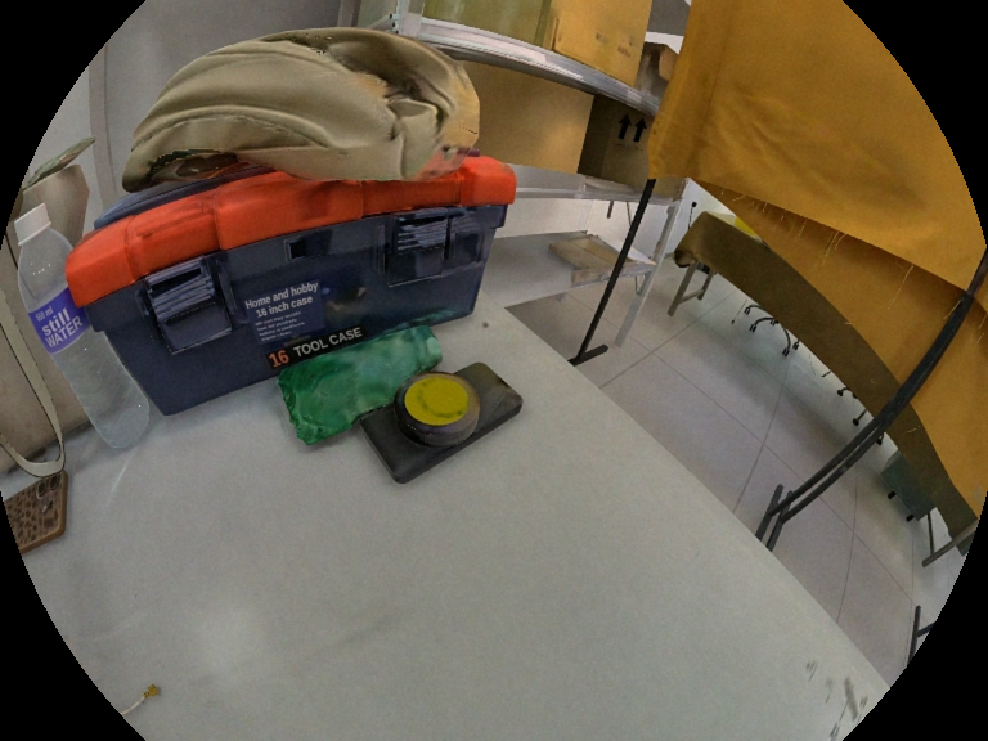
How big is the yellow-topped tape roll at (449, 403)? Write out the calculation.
Real size: about 6.4 cm
Edge pixels: (393, 409), (479, 409)
Size in the image = 479 - 393 = 86 px
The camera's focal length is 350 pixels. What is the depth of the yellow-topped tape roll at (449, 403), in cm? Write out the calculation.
Distance = focal length * real size / size in the image = 350 * 6.4 / 86 = 26.0 cm
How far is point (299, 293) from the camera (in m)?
0.248
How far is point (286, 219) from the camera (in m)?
0.201
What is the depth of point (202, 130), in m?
0.138
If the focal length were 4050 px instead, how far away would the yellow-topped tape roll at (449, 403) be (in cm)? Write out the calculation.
Distance = focal length * real size / size in the image = 4050 * 6.4 / 86 = 301.4 cm
